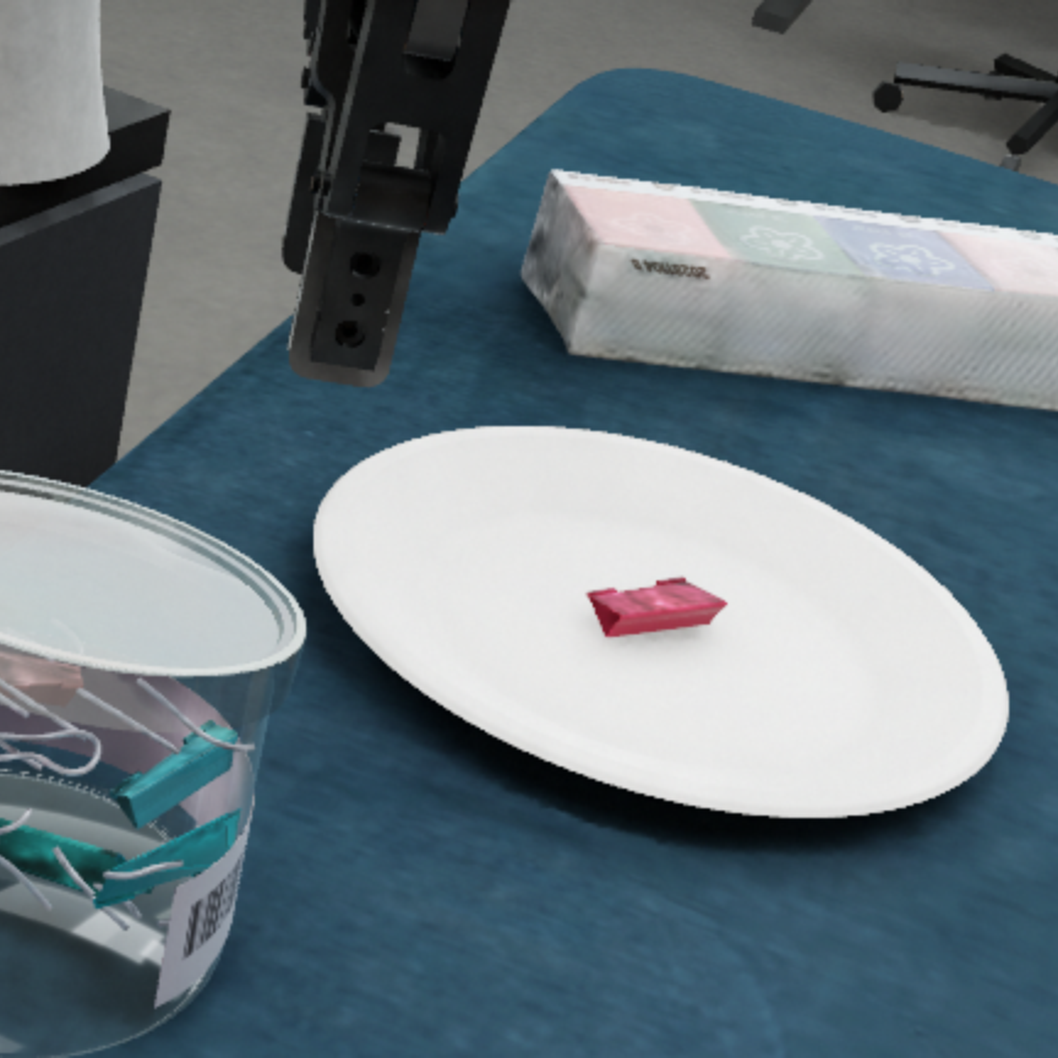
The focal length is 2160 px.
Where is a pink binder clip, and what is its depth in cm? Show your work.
Position in the image: (620, 606)
Opposite edges: (595, 613), (717, 597)
Size in the image = sqrt((717 - 595)^2 + (613 - 597)^2) = 123 px
True size ≈ 3.7 cm
Depth = focal length * true size / size in the image = 2160 * 3.7 / 123 = 65.0 cm
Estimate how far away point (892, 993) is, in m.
0.510
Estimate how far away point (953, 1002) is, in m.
0.512
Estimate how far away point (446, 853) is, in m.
0.523
